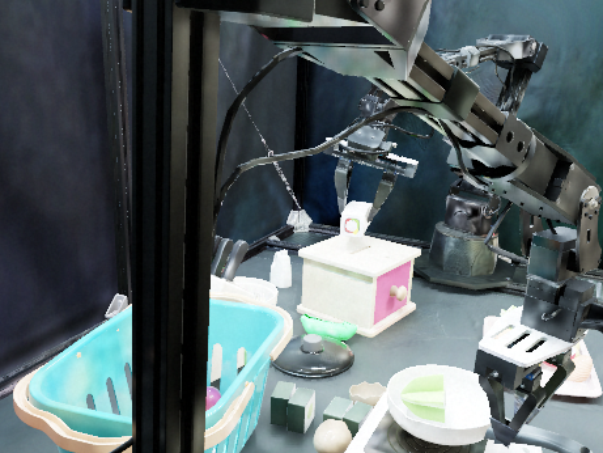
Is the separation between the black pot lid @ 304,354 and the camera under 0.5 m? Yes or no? No.
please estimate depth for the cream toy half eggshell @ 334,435 0.595 m.
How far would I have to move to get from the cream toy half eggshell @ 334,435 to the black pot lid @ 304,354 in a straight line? 0.219 m.
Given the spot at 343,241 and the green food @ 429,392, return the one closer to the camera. The green food @ 429,392.
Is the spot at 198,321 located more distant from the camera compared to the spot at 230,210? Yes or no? No.
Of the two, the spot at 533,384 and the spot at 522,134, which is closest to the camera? The spot at 522,134.
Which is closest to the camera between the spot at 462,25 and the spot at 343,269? The spot at 343,269.
